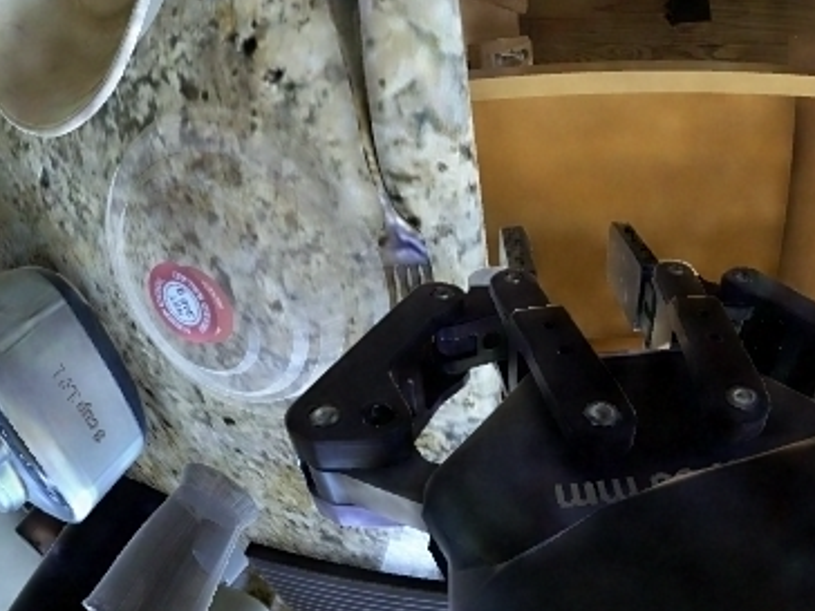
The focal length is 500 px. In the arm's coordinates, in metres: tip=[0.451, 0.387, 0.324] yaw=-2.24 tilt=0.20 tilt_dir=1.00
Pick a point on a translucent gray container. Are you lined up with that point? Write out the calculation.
Translucent gray container: pixel (209, 522)
Where the gripper would land: (566, 126)
Offset right in the image ≈ -0.284 m
Offset up in the image ≈ -0.279 m
Image right, in the arm's axes = (cos(yaw), sin(yaw)) = (cos(-2.24), sin(-2.24)) = (-0.620, -0.784)
Image up, in the arm's axes = (-sin(yaw), cos(yaw)) = (0.784, -0.620)
Move = offset right * image right + offset up * image up = -0.284 * (-0.620, -0.784) + (-0.279) * (0.784, -0.620) = (-0.043, 0.396) m
New position = tip + move = (0.451, 0.387) + (-0.043, 0.396) = (0.408, 0.783) m
Length of the move = sqrt((-0.043)^2 + 0.396^2) = 0.398 m
Lined up (within 0.02 m)? 0.398 >= 0.02, so no
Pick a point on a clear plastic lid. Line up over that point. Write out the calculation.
Clear plastic lid: pixel (263, 254)
Where the gripper would land: (566, 126)
Offset right in the image ≈ -0.147 m
Offset up in the image ≈ -0.022 m
Image right, in the arm's axes = (cos(yaw), sin(yaw)) = (cos(-2.24), sin(-2.24)) = (-0.620, -0.784)
Image up, in the arm's axes = (-sin(yaw), cos(yaw)) = (0.784, -0.620)
Move = offset right * image right + offset up * image up = -0.147 * (-0.620, -0.784) + (-0.022) * (0.784, -0.620) = (0.074, 0.129) m
New position = tip + move = (0.451, 0.387) + (0.074, 0.129) = (0.525, 0.516) m
Length of the move = sqrt(0.074^2 + 0.129^2) = 0.149 m
Lined up before moving (within 0.02 m)? 0.149 >= 0.02, so no
